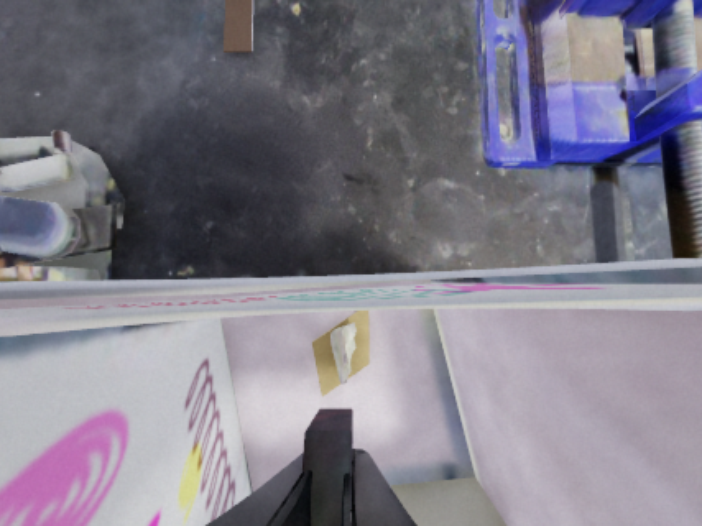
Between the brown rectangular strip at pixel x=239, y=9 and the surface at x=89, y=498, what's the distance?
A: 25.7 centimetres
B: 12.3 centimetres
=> A
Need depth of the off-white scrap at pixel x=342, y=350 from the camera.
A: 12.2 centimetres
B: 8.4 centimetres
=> A
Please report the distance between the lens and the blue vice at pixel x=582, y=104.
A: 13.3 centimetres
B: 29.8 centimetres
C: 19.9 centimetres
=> A
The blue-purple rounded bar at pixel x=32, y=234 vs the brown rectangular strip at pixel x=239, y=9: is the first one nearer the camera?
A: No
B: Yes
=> B
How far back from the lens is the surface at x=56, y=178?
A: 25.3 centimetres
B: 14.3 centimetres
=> B
